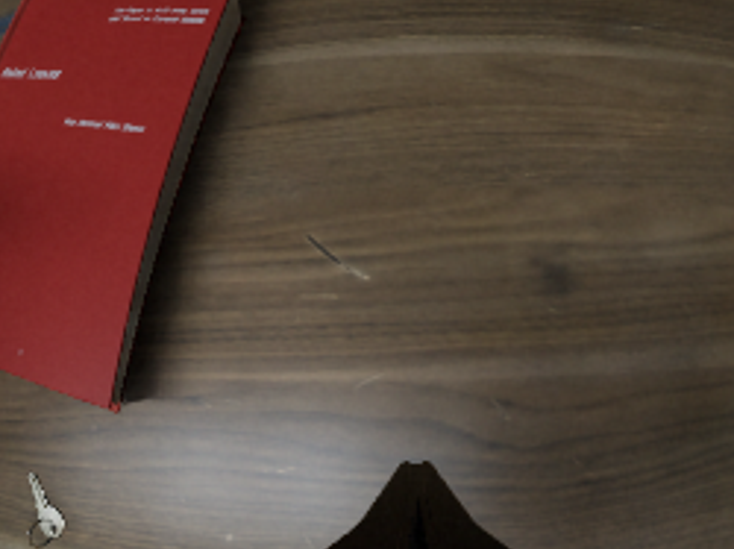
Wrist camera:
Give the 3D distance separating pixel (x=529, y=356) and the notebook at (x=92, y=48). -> 28.6 cm
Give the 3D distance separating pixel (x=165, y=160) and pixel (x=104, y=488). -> 17.3 cm
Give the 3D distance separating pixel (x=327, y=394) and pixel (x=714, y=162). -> 23.8 cm
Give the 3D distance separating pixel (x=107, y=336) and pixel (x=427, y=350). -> 15.0 cm
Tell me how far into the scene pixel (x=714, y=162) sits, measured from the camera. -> 27.1 cm
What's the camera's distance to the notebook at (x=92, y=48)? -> 28.6 cm
